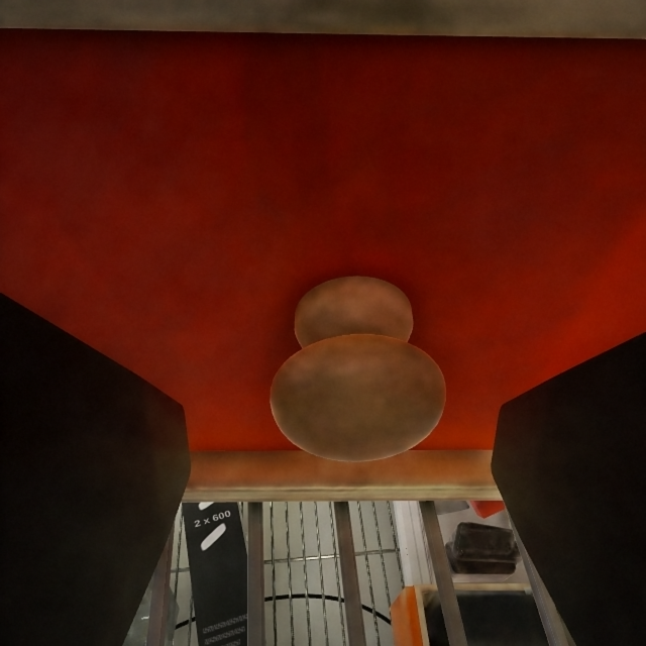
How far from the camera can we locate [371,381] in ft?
0.203

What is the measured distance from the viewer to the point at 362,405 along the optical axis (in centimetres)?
6.3

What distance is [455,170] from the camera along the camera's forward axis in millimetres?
63

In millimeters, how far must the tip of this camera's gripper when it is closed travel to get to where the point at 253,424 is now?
36

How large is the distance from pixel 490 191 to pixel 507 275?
0.62 inches

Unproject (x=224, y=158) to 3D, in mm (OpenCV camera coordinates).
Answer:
(-11, -19, 61)

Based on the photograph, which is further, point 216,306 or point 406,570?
point 406,570

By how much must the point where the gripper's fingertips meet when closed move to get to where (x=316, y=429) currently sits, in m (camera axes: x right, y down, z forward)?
(-0.003, -0.003, -0.010)

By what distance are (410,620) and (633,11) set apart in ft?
1.493

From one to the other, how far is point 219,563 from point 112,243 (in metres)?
0.560

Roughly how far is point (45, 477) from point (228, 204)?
0.039m

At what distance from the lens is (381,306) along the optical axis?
7.4 cm

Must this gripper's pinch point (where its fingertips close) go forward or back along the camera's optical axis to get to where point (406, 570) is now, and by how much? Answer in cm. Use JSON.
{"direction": "forward", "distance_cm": 42.6}

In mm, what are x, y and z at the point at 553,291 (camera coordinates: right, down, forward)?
(35, -5, 79)

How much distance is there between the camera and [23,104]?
0.184ft

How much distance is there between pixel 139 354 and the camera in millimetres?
90

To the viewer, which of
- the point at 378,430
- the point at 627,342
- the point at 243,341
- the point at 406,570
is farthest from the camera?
the point at 406,570

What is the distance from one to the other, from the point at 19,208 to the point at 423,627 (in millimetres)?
444

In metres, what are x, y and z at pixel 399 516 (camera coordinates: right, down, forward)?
(0.078, 0.198, 0.537)

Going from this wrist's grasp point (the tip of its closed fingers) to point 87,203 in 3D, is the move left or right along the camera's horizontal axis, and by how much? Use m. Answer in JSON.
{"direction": "left", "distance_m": 0.032}

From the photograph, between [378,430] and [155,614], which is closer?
[378,430]

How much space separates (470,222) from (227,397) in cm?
5.6

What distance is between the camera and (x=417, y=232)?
70 mm

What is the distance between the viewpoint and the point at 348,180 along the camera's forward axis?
6.4cm

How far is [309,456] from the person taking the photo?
0.117 m

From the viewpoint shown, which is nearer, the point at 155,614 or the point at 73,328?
the point at 73,328

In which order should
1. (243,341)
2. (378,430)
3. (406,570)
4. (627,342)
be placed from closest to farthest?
(627,342), (378,430), (243,341), (406,570)
